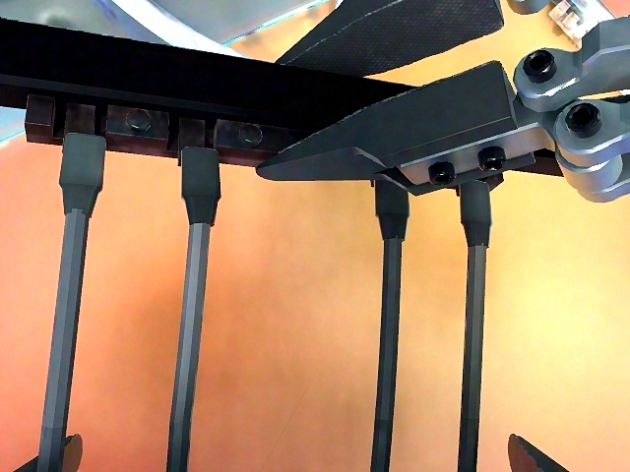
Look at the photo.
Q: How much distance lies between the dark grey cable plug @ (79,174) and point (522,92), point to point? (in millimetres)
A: Roughly 84mm.
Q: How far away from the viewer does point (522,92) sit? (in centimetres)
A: Point (522,92) sits about 11.0cm away.
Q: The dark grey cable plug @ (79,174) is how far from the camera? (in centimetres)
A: The camera is 12.4cm from the dark grey cable plug @ (79,174).
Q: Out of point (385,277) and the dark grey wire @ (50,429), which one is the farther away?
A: Point (385,277), it's more distant.
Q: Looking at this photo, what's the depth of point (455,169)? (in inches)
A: About 5.0in from the camera.
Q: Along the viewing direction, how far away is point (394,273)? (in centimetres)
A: Looks like 14.1cm.
